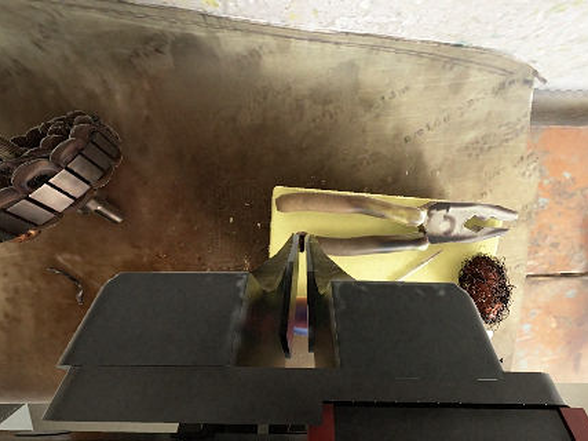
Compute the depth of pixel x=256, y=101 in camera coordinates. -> Roughly 25.3 centimeters from the viewpoint.
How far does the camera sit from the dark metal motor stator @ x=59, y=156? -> I'd say 17.9 centimeters.
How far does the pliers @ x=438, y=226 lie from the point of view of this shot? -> 17.3 centimeters, roughly.
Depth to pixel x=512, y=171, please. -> 25.1 centimeters or so.
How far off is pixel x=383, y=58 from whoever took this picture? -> Somewhere near 21.3 centimeters.
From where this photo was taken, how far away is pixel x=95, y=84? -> Its depth is about 25.1 centimeters.
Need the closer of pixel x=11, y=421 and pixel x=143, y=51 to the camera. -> Closer: pixel x=143, y=51
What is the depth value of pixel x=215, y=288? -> About 3.3 centimeters.
